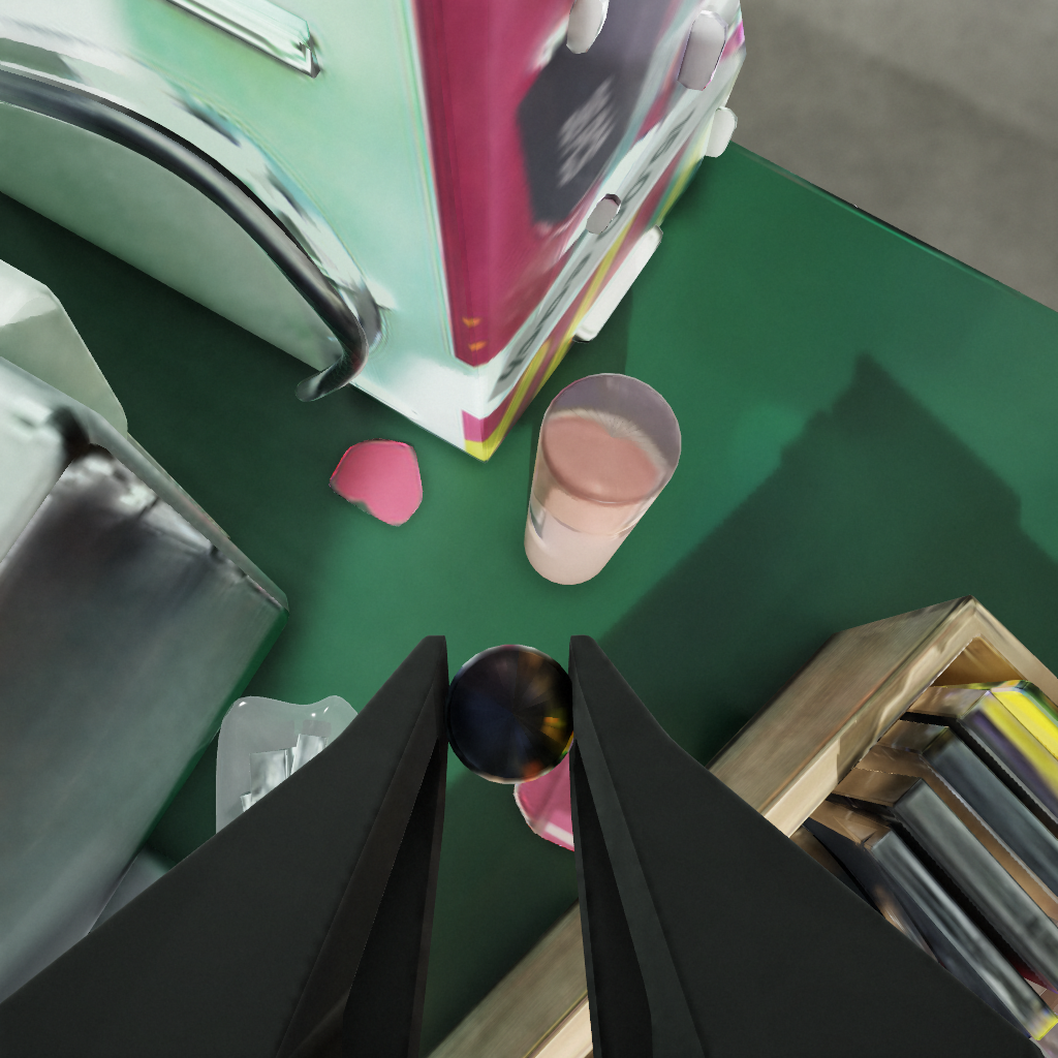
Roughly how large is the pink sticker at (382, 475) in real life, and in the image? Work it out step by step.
Actual size ≈ 3.7 cm
Edges: (343, 456), (422, 496)
Apparent size = √((422 - 343)² + (496 - 456)²) = 89 px
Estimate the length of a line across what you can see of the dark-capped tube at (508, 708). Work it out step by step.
Actual size ≈ 1.8 cm
Edges: (508, 644), (508, 784)
Apparent size = 784 - 644 = 140 px
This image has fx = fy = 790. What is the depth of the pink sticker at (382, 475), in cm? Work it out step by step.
Distance from the camera = focal length × actual size / apparent size = 790 × 3.7 / 89 = 32.8 cm
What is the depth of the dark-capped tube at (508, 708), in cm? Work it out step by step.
Distance from the camera = focal length × actual size / apparent size = 790 × 1.8 / 140 = 10.2 cm
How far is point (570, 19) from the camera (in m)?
0.14
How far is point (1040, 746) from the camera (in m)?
0.20
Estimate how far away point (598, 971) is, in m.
0.09
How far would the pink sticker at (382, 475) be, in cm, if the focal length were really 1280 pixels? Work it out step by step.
Distance from the camera = focal length × actual size / apparent size = 1280 × 3.7 / 89 = 53.2 cm
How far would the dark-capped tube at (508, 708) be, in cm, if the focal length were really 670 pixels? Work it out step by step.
Distance from the camera = focal length × actual size / apparent size = 670 × 1.8 / 140 = 8.6 cm
